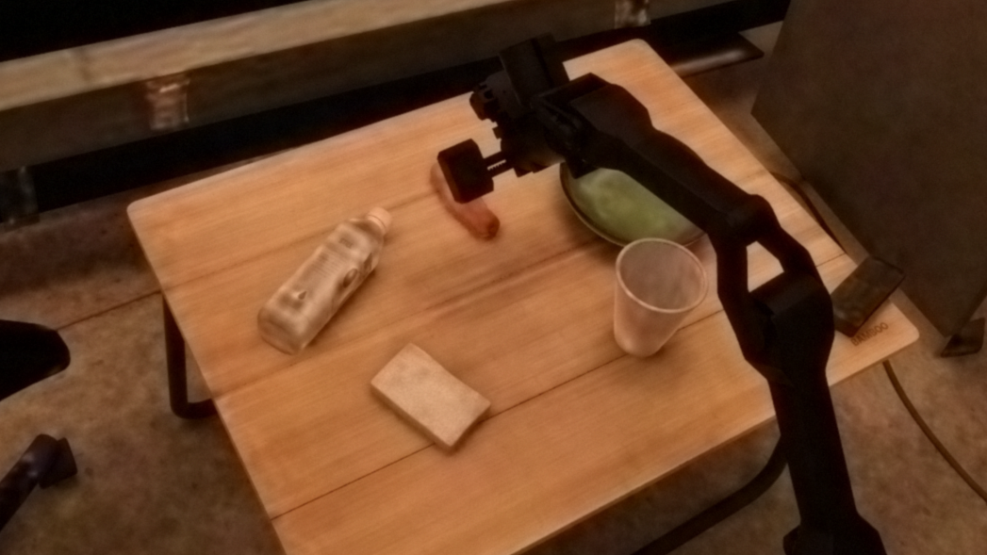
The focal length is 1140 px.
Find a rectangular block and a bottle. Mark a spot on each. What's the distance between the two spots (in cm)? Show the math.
Rectangular block: at (439, 398), depth ≈ 121.9 cm
Bottle: at (305, 287), depth ≈ 124.9 cm
Gap in the image plane ≈ 18.6 cm
Depth gap = 124.9 - 121.9 = 3.0 cm
Total distance = √(gap in the image plane² + depth gap²) = √(18.6² + 3.0²) = 18.8 cm
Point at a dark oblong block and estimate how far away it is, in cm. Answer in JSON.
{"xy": [862, 305], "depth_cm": 137.4}
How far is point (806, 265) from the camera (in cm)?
99.1
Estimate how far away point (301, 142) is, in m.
2.102
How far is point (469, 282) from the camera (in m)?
1.357
